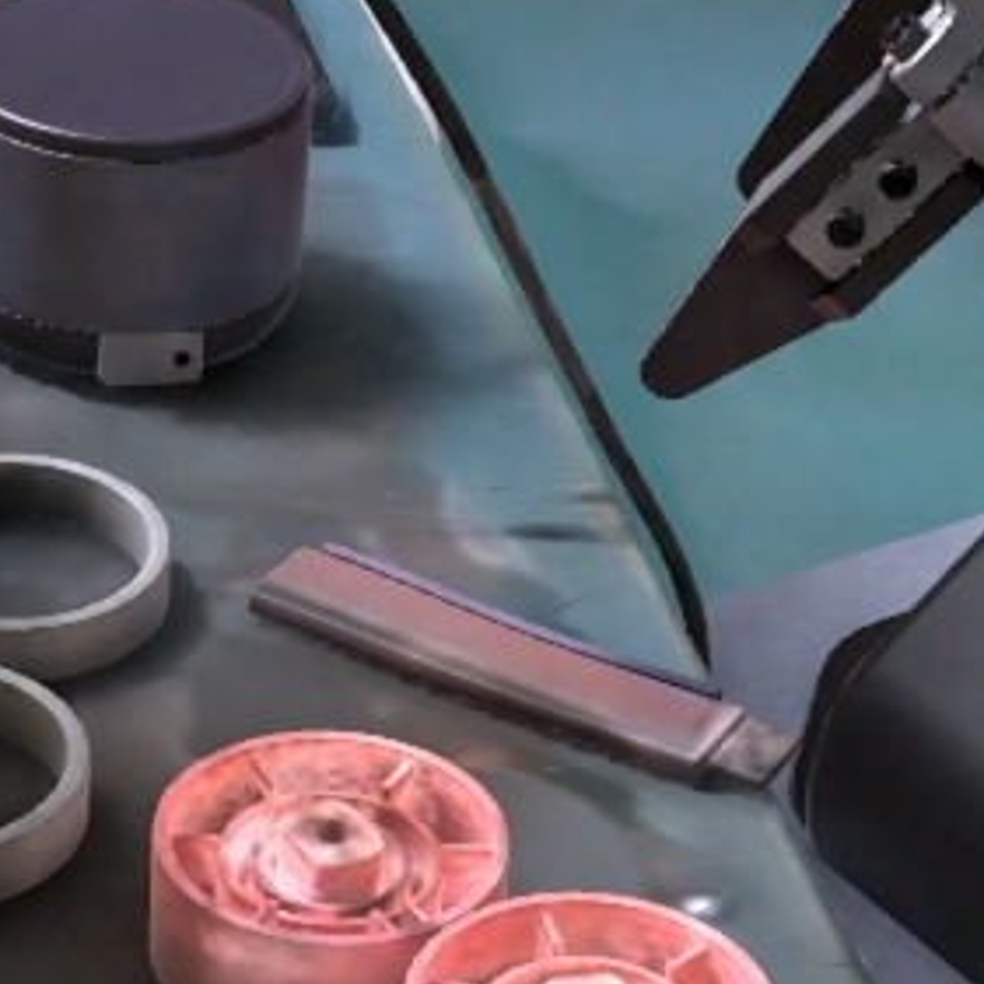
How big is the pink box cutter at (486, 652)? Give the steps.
Physical size ≈ 10.0 cm
Opposite edges: (273, 573), (783, 764)
Size in pixels = √((783 - 273)² + (764 - 573)²) = 545 px
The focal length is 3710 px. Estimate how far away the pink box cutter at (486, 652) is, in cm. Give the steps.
Depth = focal length × physical size / size in pixels = 3710 × 10.0 / 545 = 68.1 cm
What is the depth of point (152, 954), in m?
0.577
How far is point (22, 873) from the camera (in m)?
0.589
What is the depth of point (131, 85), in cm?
71.6
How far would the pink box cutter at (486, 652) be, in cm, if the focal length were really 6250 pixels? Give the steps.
Depth = focal length × physical size / size in pixels = 6250 × 10.0 / 545 = 114.7 cm
